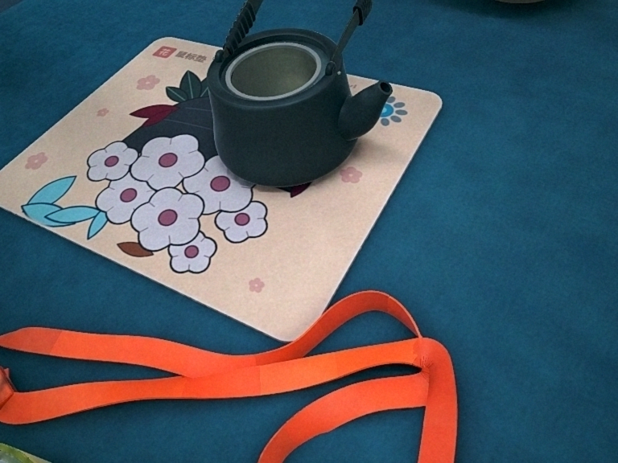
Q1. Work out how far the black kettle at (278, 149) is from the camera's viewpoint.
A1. approx. 26.8 cm

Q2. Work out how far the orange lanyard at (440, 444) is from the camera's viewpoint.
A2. approx. 19.2 cm

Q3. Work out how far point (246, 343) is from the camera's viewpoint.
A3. approx. 23.5 cm

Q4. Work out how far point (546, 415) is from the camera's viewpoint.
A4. approx. 19.9 cm

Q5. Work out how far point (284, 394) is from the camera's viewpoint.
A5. approx. 21.8 cm

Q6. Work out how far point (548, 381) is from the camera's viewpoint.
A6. approx. 20.7 cm

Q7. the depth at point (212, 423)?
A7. approx. 21.4 cm

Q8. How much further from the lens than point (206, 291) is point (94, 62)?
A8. approx. 16.6 cm

